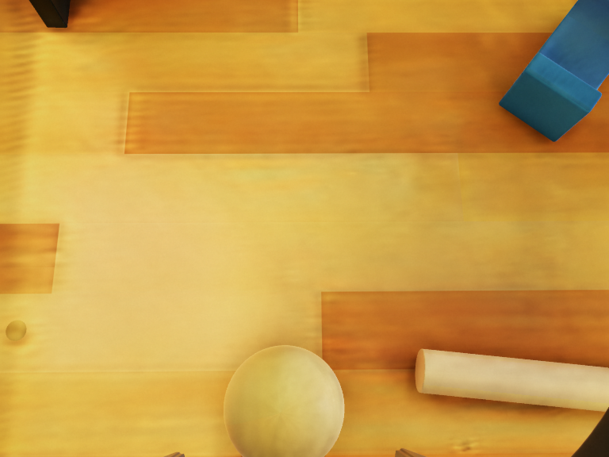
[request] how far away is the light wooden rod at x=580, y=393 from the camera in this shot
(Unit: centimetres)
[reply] About 18.4 centimetres.
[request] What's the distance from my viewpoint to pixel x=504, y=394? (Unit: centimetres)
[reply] 18.5 centimetres, roughly.
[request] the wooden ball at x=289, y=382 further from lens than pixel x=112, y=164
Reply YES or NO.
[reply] NO
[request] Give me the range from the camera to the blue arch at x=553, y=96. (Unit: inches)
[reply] Approximately 8.0 inches.
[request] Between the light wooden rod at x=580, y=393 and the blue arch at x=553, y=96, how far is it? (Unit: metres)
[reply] Somewhere around 0.112 metres.
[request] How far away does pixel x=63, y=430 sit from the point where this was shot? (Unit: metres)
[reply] Looks like 0.193 metres.
